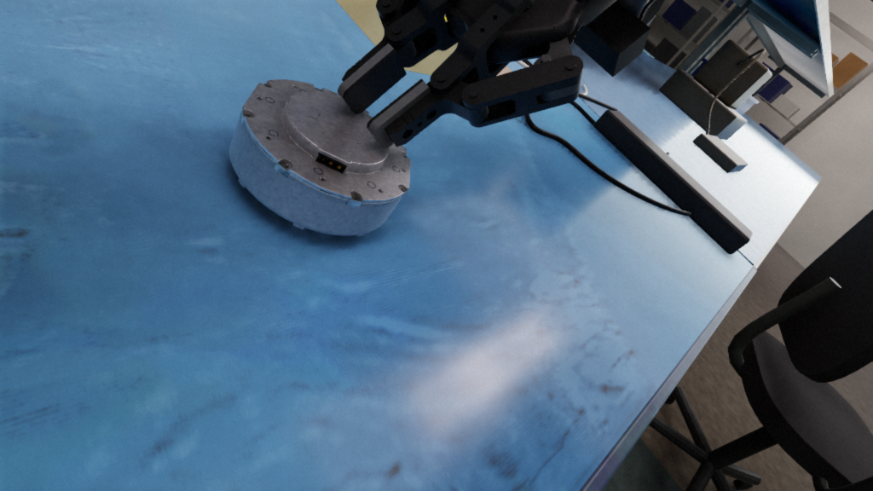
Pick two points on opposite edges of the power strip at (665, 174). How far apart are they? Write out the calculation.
True span ≈ 27.7 cm
Edges: (601, 116), (743, 245)
Apparent span = √((743 − 601)² + (245 − 116)²) = 192 px
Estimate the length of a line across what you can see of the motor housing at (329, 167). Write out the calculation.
True span ≈ 8.9 cm
Edges: (242, 108), (392, 210)
Apparent span = √((392 − 242)² + (210 − 108)²) = 181 px
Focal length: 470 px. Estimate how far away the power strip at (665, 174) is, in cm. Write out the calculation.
Depth = focal length × true span ÷ apparent span = 470 × 27.7 ÷ 192 = 67.8 cm
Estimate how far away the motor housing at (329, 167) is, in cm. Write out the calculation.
Depth = focal length × true span ÷ apparent span = 470 × 8.9 ÷ 181 = 23.1 cm
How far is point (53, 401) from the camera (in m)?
0.14
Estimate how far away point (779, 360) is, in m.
1.39
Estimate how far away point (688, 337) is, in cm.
41.9
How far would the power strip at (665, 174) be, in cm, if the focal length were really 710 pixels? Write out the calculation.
Depth = focal length × true span ÷ apparent span = 710 × 27.7 ÷ 192 = 102.4 cm
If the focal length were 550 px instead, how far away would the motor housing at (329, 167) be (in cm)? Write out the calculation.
Depth = focal length × true span ÷ apparent span = 550 × 8.9 ÷ 181 = 27.0 cm
